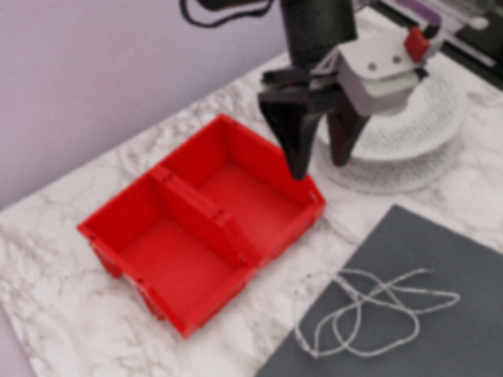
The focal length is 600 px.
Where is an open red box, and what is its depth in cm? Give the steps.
Pixel: (224, 186)
Opposite edges: (154, 165), (255, 275)
Apparent span = √((255 - 154)² + (275 - 165)²) = 149 px
Real span ≈ 18.9 cm
Distance = focal length · real span / apparent span = 600 · 18.9 / 149 = 76.1 cm
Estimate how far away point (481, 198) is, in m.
0.744
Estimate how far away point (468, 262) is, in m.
0.646
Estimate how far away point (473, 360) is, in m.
0.585
